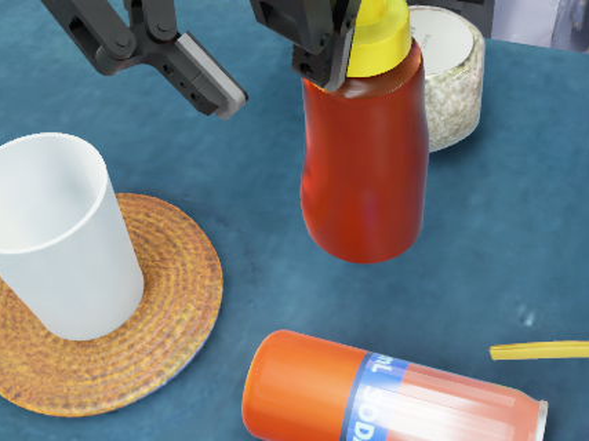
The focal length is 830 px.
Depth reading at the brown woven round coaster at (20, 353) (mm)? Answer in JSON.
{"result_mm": 492}
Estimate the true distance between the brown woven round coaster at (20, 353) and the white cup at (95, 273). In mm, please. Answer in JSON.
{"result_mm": 88}
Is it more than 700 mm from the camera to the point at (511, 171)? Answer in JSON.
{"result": false}
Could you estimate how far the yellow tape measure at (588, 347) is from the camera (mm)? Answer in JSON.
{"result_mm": 398}
